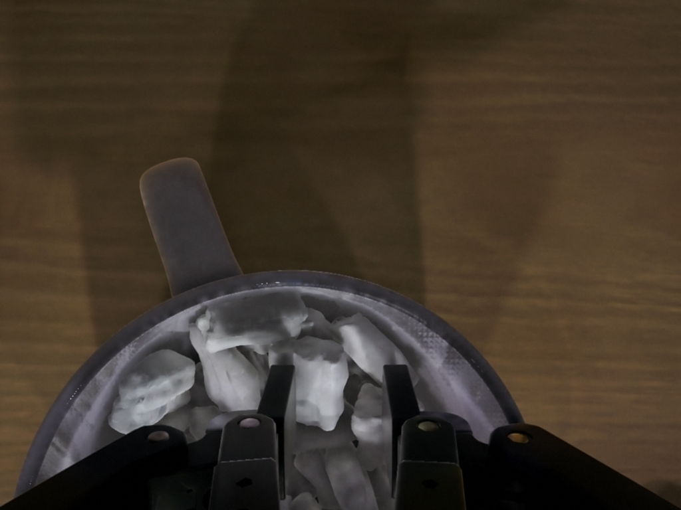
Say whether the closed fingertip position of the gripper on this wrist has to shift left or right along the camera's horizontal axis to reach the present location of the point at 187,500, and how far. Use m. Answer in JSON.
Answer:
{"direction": "left", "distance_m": 0.032}

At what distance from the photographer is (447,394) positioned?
19.4 cm

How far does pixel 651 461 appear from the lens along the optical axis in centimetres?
24.5

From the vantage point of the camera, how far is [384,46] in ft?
0.77

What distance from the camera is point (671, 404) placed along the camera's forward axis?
0.25m

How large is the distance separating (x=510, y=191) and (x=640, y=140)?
0.192ft

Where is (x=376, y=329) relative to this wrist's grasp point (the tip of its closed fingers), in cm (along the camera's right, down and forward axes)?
(1.1, -1.9, 0.9)

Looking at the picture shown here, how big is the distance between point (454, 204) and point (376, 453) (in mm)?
97

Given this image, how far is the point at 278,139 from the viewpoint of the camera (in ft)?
0.75

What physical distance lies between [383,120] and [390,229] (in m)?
0.04

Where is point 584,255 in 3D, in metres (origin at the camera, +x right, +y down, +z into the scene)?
(0.095, 0.000, 0.244)

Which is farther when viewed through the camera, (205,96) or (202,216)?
(205,96)

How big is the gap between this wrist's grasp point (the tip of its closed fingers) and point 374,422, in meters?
0.01

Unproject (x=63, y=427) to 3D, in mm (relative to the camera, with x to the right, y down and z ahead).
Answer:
(-61, 38, 138)

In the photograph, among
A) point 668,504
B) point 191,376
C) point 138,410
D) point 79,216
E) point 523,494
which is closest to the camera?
point 668,504

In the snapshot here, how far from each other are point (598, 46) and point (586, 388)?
0.14 metres

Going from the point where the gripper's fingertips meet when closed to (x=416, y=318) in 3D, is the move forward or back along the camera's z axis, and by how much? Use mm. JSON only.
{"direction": "back", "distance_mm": 42}

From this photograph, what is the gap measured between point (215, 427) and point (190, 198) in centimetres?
5.5

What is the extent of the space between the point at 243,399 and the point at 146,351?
0.03 meters

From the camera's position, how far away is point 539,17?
244 mm

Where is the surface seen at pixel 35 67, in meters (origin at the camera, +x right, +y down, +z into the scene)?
(-0.107, -0.066, 0.219)

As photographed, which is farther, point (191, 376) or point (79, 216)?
point (79, 216)

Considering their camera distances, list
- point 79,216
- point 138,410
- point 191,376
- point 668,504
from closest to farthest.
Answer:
point 668,504, point 138,410, point 191,376, point 79,216

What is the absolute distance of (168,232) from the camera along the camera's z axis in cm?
14.7

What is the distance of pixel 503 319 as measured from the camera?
0.24 meters

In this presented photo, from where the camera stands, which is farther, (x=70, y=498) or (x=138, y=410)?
(x=138, y=410)

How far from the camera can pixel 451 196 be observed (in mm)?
237
